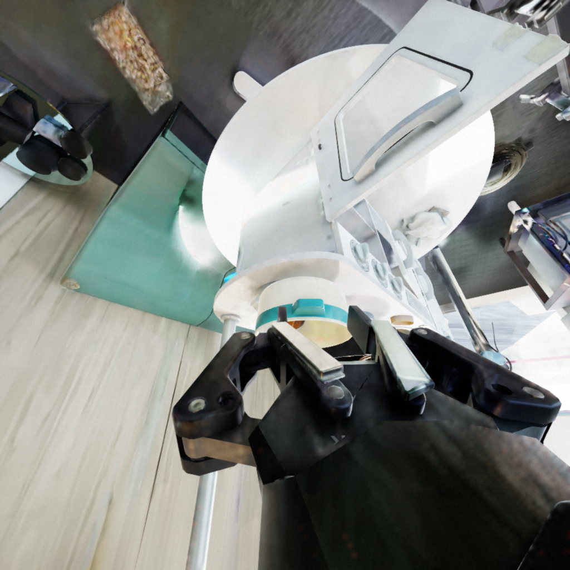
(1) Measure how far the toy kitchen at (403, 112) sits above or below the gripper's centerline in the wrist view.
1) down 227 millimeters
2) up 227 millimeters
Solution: 2)
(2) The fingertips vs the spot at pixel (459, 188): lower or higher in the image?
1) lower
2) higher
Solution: 1)
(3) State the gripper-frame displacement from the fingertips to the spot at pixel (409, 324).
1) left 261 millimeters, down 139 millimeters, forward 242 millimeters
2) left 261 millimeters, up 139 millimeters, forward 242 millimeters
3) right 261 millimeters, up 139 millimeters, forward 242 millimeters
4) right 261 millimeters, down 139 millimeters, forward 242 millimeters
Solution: 4)
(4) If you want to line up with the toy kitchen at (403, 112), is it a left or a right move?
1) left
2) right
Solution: 2)
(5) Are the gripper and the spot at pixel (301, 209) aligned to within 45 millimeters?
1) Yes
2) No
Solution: 2)
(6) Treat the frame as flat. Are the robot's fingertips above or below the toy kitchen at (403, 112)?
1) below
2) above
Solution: 1)
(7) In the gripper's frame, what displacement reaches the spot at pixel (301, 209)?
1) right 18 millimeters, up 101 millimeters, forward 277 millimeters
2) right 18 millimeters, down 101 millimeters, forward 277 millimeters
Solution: 1)
